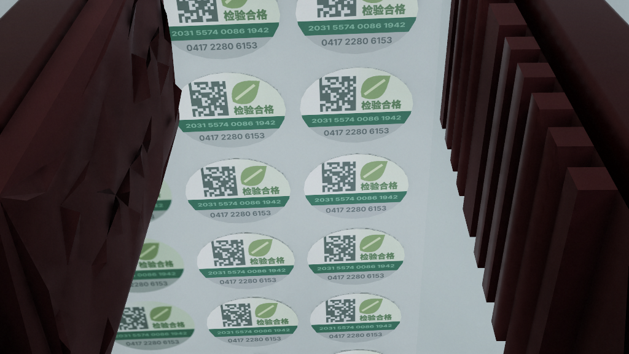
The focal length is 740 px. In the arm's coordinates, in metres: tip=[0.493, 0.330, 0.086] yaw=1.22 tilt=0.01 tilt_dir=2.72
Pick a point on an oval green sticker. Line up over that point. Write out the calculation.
Oval green sticker: at (238, 118)
Where the gripper would land: above the picture
Error right in the picture ≈ -0.017 m
Error up in the picture ≈ -0.047 m
Picture right, in the arm's axes = (cos(yaw), sin(yaw)) = (cos(1.22), sin(1.22)) = (0.344, 0.939)
Picture up, in the arm's axes = (-sin(yaw), cos(yaw)) = (-0.939, 0.344)
Move = error right × picture right + error up × picture up = -0.017 × (0.344, 0.939) + (-0.047) × (-0.939, 0.344) = (0.038, -0.032) m
Goal = tip + move = (0.493, 0.330) + (0.038, -0.032) = (0.531, 0.298) m
Distance to move = √(0.038² + (-0.032)²) = 0.050 m
Lined up to begin with (within 0.02 m)? 0.050 ≥ 0.02, so no
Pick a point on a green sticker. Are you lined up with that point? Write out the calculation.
Green sticker: at (359, 327)
Where the gripper would land: above the picture
Error right in the picture ≈ 0.010 m
Error up in the picture ≈ -0.110 m
Picture right, in the arm's axes = (cos(yaw), sin(yaw)) = (cos(1.22), sin(1.22)) = (0.344, 0.939)
Picture up, in the arm's axes = (-sin(yaw), cos(yaw)) = (-0.939, 0.344)
Move = error right × picture right + error up × picture up = 0.010 × (0.344, 0.939) + (-0.110) × (-0.939, 0.344) = (0.107, -0.028) m
Goal = tip + move = (0.493, 0.330) + (0.107, -0.028) = (0.600, 0.302) m
Distance to move = √(0.107² + (-0.028)²) = 0.111 m
Lined up (within 0.02 m)? 0.111 ≥ 0.02, so no
